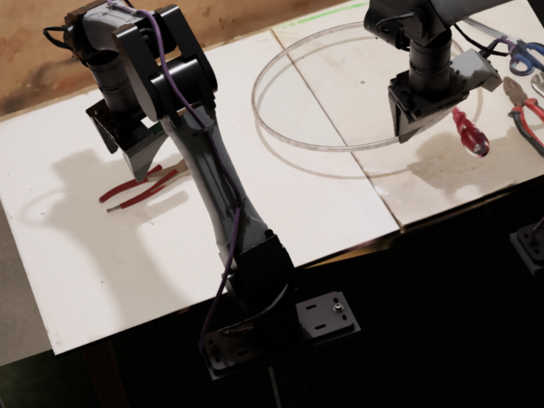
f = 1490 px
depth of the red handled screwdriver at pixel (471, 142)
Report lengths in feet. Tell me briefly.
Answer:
That's 7.3 ft.
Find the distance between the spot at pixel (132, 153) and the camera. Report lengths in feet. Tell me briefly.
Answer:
It's about 7.1 ft away.
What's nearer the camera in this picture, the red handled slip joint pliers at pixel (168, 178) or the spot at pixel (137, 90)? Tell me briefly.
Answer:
The spot at pixel (137, 90).
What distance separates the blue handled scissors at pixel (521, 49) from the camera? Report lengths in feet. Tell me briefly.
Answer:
The camera is 7.9 ft from the blue handled scissors at pixel (521, 49).
